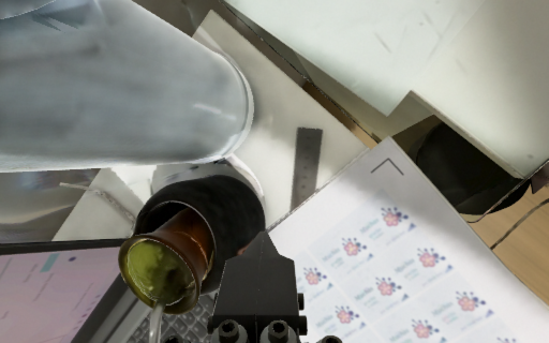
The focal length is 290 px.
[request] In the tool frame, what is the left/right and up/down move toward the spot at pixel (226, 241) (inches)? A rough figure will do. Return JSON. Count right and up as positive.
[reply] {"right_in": -1, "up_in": -2}
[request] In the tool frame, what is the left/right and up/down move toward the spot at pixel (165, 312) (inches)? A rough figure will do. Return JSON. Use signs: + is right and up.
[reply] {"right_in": -3, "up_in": -4}
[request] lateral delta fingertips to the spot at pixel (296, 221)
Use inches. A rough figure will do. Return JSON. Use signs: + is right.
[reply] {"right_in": 1}
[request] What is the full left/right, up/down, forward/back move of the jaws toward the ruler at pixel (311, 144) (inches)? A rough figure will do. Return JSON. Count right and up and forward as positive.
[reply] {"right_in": 2, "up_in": 0, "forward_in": 6}
